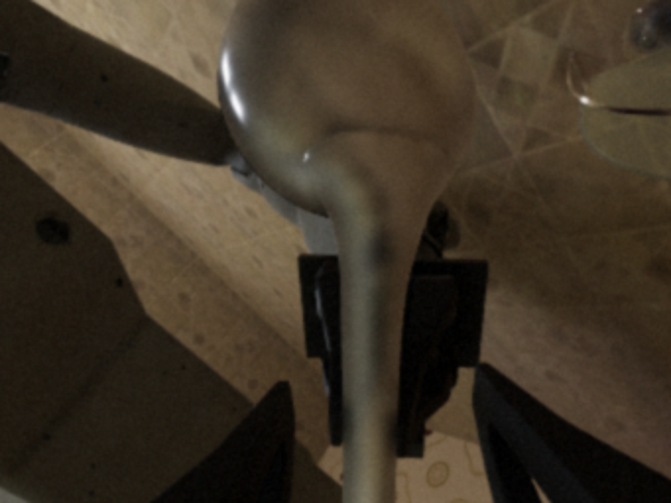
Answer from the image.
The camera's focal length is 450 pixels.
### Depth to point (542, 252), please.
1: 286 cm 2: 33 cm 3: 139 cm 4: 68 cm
4

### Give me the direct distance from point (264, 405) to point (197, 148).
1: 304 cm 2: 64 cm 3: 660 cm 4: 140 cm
2

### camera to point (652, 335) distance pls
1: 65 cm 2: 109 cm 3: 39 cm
1

